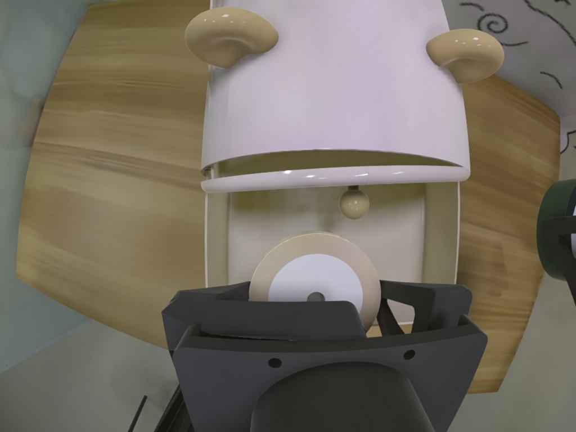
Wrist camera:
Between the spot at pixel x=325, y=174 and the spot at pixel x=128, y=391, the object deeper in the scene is the spot at pixel x=128, y=391.
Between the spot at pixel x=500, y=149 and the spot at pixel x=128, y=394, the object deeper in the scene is the spot at pixel x=128, y=394.
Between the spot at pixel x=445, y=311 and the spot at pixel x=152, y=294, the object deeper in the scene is the spot at pixel x=152, y=294.
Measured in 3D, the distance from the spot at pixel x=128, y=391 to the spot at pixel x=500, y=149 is 172.8 cm.
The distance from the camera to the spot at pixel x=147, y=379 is 113.5 cm.
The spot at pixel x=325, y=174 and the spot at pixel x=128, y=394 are 161.2 cm apart.
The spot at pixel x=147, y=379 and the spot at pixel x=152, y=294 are 112.6 cm apart.
